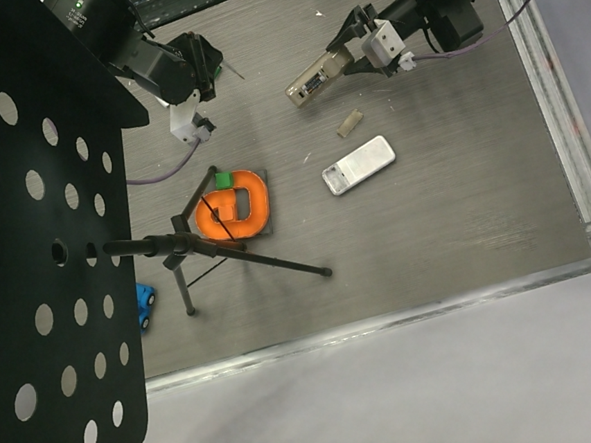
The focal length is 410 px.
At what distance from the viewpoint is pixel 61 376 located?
297mm

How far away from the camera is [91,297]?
13.92 inches

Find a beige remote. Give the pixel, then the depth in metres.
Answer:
(341,58), 0.718 metres

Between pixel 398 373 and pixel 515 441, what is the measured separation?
0.744 feet

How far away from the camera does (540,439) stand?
0.263m

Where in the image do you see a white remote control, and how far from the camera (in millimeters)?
(348, 176), 766 millimeters

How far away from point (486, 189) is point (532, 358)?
1.318 ft

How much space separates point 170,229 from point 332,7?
1.802 ft

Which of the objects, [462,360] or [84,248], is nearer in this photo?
[84,248]

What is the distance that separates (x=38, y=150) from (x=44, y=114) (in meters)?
0.034

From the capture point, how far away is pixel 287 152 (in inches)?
31.85

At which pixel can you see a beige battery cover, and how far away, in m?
(350, 121), 0.790 m

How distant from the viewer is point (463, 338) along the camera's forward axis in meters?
0.557

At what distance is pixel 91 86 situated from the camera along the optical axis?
36.6cm

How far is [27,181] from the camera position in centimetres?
90.7

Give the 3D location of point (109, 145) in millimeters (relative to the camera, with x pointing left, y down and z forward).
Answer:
(194, -79, 432)

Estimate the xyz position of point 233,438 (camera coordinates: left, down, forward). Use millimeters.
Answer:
(67, 236, 447)

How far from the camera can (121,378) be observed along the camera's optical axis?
388 millimetres
